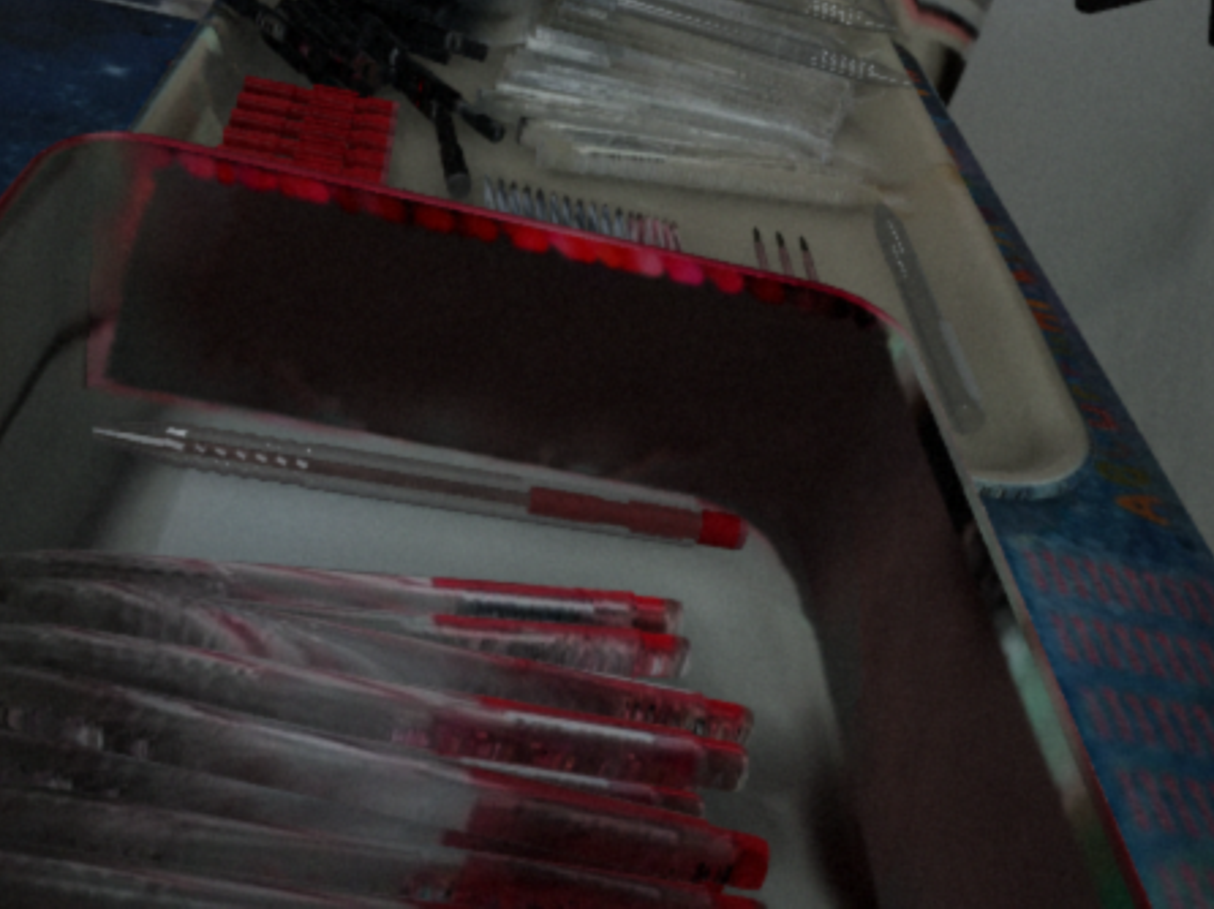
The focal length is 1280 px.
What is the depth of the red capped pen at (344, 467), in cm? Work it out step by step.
Real size ≈ 13.7 cm
Edge pixels: (93, 429), (748, 529)
Apparent size = √((748 - 93)² + (529 - 429)²) = 663 px
Distance = focal length × real size / apparent size = 1280 × 13.7 / 663 = 26.4 cm
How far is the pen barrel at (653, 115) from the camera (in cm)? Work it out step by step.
Real size ≈ 12.6 cm
Edge pixels: (495, 81), (832, 155)
Apparent size = √((832 - 495)² + (155 - 81)²) = 345 px
Distance = focal length × real size / apparent size = 1280 × 12.6 / 345 = 46.7 cm
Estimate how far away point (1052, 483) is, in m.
0.31
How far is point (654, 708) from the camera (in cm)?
22.8
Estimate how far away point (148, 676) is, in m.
0.20
